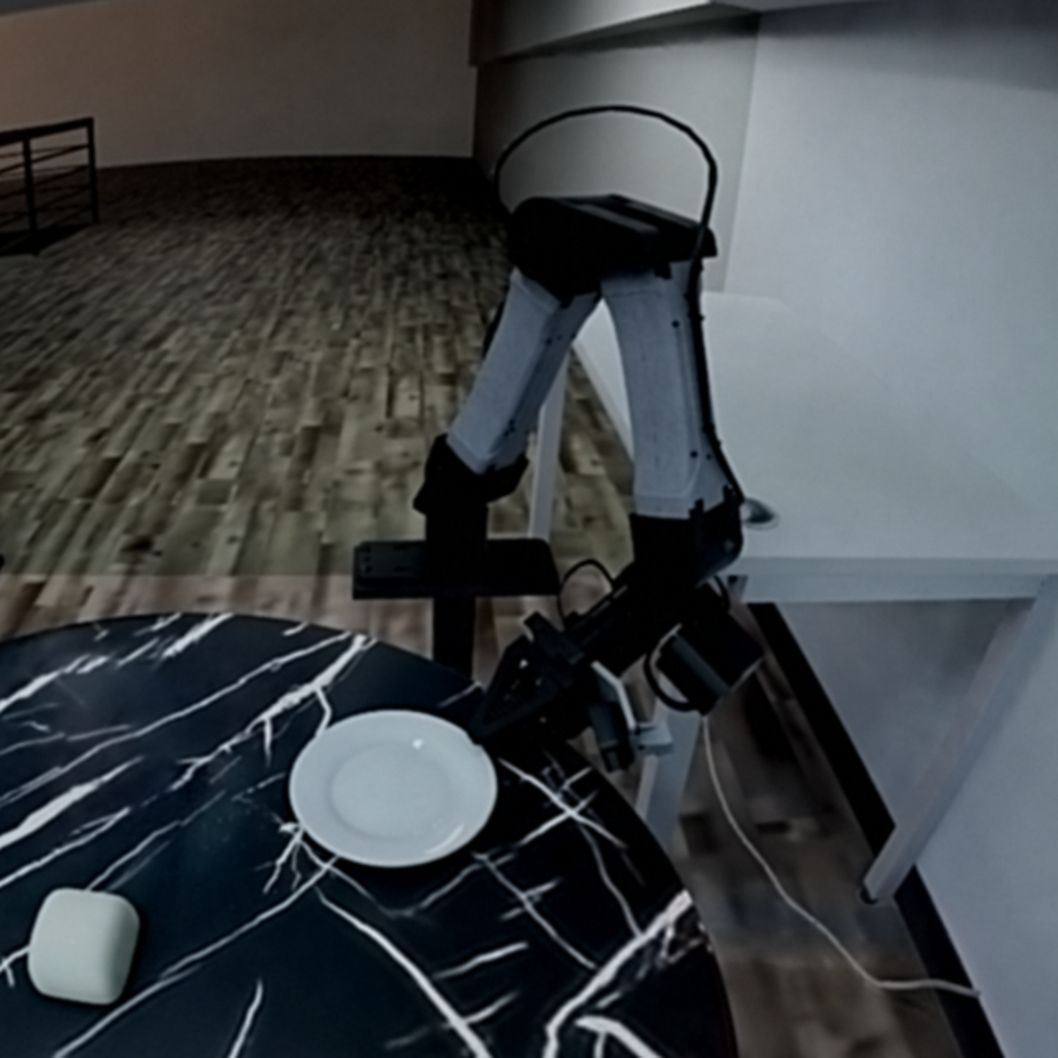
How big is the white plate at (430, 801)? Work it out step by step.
Real size ≈ 15.4 cm
Opposite edges: (288, 788), (497, 788)
Size in the image = 497 - 288 = 209 px
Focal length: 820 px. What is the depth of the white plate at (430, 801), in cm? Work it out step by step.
Depth = focal length × real size / size in the image = 820 × 15.4 / 209 = 60.4 cm
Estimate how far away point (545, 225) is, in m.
0.549
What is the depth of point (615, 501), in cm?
254.4
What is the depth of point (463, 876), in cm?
53.9
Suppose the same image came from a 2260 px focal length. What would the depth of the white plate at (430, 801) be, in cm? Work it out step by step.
Depth = focal length × real size / size in the image = 2260 × 15.4 / 209 = 166.5 cm
